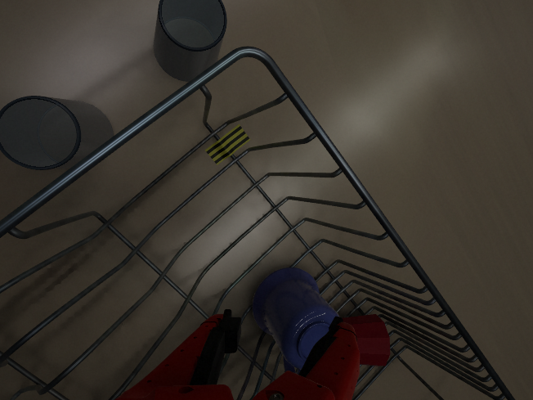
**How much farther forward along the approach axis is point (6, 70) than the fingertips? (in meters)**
0.051 meters

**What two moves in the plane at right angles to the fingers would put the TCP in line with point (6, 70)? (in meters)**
0.166 meters left, 0.137 meters up

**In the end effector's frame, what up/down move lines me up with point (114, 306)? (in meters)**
0.030 meters down

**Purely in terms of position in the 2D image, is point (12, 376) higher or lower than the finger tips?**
Lower

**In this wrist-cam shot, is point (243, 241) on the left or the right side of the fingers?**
Left

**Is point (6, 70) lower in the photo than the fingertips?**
No

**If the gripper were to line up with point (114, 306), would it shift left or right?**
Left

